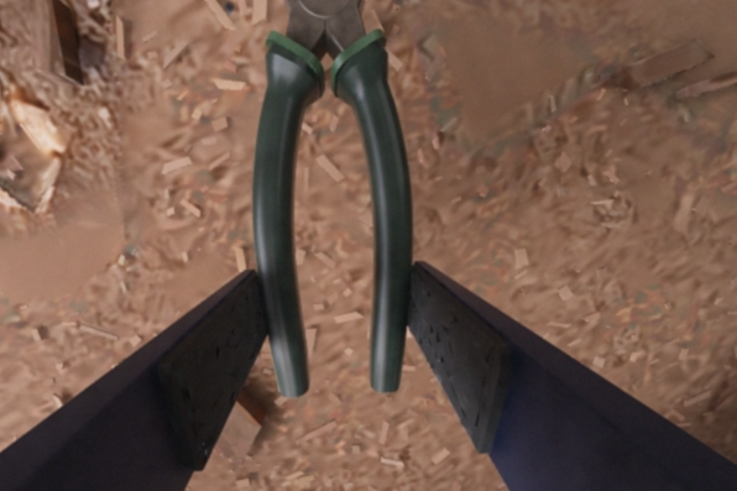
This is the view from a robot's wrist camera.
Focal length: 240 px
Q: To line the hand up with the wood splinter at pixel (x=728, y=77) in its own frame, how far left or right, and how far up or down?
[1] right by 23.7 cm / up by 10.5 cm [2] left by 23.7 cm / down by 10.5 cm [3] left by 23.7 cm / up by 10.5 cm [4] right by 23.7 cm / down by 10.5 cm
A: [1]
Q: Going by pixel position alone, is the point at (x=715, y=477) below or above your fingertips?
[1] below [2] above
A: [1]
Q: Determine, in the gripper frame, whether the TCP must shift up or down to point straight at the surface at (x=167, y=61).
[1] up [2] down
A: [1]
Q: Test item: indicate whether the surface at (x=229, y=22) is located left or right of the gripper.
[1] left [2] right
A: [1]
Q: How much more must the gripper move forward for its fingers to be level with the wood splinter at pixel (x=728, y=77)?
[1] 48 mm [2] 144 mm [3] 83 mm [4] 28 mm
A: [3]
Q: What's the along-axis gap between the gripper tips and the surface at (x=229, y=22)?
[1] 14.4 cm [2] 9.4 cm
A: [2]
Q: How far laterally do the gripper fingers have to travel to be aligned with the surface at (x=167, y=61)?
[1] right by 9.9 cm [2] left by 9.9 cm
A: [2]
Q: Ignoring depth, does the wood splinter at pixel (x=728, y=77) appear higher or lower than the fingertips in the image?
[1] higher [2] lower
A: [1]
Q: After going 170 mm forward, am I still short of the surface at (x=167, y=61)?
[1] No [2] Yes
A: [1]
